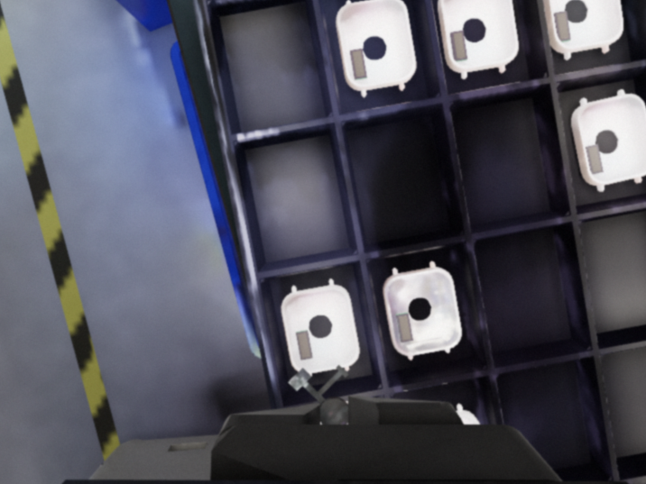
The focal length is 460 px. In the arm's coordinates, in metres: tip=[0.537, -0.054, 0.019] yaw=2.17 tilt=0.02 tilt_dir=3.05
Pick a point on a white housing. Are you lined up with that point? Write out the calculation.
White housing: pixel (424, 336)
Going straight down, the gripper lands at: (329, 355)
Error right in the image ≈ 0.053 m
Error up in the image ≈ 0.011 m
Image right, in the arm's axes = (cos(yaw), sin(yaw)) = (cos(2.17), sin(2.17)) = (-0.564, 0.826)
Image up, in the arm's axes = (-sin(yaw), cos(yaw)) = (-0.826, -0.564)
Move = error right × image right + error up × image up = 0.053 × (-0.564, 0.826) + 0.011 × (-0.826, -0.564) = (-0.039, 0.038) m
Goal = tip + move = (0.537, -0.054) + (-0.039, 0.038) = (0.498, -0.016) m
Length of the move = √((-0.039)² + 0.038²) = 0.054 m
Lined up (within 0.02 m)? 0.054 ≥ 0.02, so no
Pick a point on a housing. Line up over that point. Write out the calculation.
Housing: pixel (485, 5)
Going straight down, the gripper lands at: (329, 355)
Error right in the image ≈ 0.085 m
Error up in the image ≈ 0.194 m
Image right, in the arm's axes = (cos(yaw), sin(yaw)) = (cos(2.17), sin(2.17)) = (-0.564, 0.826)
Image up, in the arm's axes = (-sin(yaw), cos(yaw)) = (-0.826, -0.564)
Move = error right × image right + error up × image up = 0.085 × (-0.564, 0.826) + 0.194 × (-0.826, -0.564) = (-0.208, -0.039) m
Goal = tip + move = (0.537, -0.054) + (-0.208, -0.039) = (0.329, -0.093) m
Length of the move = √((-0.208)² + (-0.039)²) = 0.212 m
Lined up already (within 0.02 m)? 0.212 ≥ 0.02, so no
